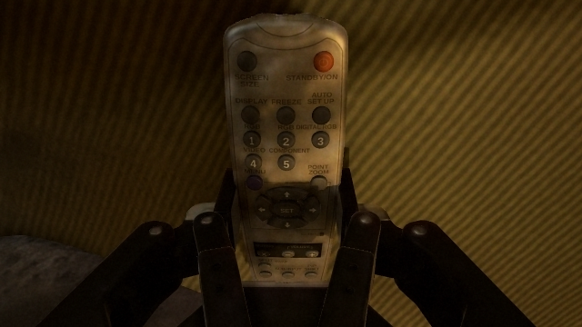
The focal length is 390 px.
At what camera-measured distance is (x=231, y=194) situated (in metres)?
0.164

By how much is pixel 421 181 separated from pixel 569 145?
0.078 meters

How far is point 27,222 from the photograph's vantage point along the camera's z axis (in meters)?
0.260

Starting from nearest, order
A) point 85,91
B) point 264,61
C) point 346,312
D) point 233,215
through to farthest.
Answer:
1. point 346,312
2. point 264,61
3. point 233,215
4. point 85,91

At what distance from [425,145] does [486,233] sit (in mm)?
81

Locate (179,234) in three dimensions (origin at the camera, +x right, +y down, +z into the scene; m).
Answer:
(-0.042, 0.027, 0.147)

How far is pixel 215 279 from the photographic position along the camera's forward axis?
0.114 m

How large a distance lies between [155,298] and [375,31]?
143 mm

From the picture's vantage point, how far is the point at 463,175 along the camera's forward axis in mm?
214

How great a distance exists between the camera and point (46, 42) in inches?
7.57

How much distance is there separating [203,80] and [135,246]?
94 millimetres

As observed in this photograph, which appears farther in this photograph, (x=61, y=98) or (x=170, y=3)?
(x=61, y=98)

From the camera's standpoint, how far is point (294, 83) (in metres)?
0.144

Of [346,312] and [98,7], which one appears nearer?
[346,312]

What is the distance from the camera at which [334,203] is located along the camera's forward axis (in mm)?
173

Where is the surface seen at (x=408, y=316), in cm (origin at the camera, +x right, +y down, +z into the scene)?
(8.5, 11.0, 28.0)

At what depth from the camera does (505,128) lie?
199mm

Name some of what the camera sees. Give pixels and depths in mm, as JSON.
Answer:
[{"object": "silver remote control", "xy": [287, 185], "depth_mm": 168}]
